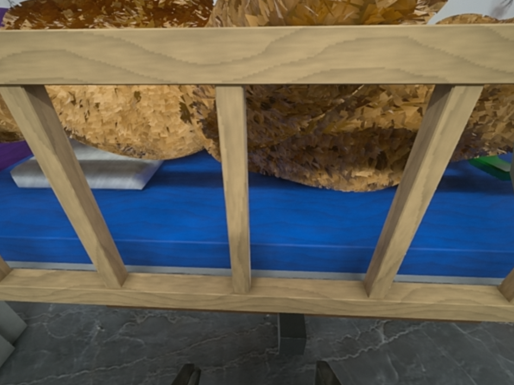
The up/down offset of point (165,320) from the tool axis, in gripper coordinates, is 49 millimetres down.
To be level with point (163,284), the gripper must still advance 12 millimetres.
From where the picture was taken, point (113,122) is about 109 millimetres away.
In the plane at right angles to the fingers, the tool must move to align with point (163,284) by 35 millimetres left and 33 millimetres up.
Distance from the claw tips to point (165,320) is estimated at 106 millimetres.
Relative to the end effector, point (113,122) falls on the left.
